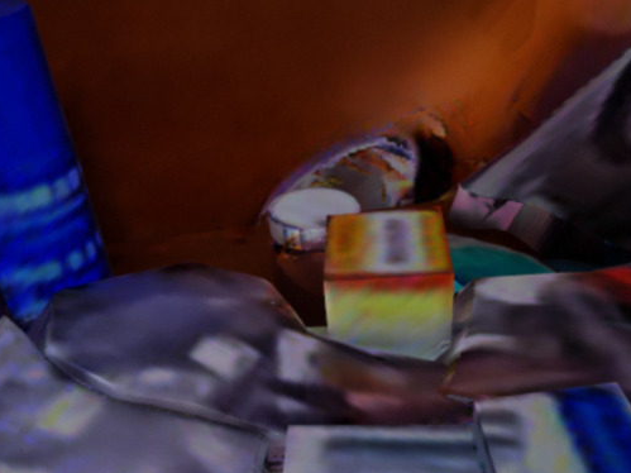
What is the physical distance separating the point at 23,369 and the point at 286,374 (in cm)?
8.3

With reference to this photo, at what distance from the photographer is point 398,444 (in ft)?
0.602

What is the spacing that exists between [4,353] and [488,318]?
0.170 meters

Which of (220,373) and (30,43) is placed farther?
(30,43)

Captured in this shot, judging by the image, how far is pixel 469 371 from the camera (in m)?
0.222

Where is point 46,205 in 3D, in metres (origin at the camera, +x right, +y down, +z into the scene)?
(-0.104, -0.012, 0.253)

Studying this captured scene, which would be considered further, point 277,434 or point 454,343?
point 454,343

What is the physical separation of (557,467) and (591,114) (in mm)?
218

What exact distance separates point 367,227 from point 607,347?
0.098 m

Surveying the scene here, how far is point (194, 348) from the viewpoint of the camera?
0.691ft

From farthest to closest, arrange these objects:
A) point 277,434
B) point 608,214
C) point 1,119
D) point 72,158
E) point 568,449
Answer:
1. point 608,214
2. point 72,158
3. point 1,119
4. point 277,434
5. point 568,449

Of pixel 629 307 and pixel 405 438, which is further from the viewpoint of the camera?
pixel 629 307

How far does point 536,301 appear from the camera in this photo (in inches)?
9.89

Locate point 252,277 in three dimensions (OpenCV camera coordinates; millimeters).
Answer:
(-26, 17, 264)

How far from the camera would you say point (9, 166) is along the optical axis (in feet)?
0.781

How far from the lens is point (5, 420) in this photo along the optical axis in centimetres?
18.4

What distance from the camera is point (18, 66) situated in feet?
0.751

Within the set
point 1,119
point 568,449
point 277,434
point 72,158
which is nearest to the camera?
point 568,449

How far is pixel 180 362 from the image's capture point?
203mm

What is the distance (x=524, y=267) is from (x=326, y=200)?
10.6 centimetres

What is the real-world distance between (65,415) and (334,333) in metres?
0.099

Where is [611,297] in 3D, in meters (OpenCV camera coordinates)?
(0.109, 0.023, 0.241)

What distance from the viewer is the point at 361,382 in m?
0.224
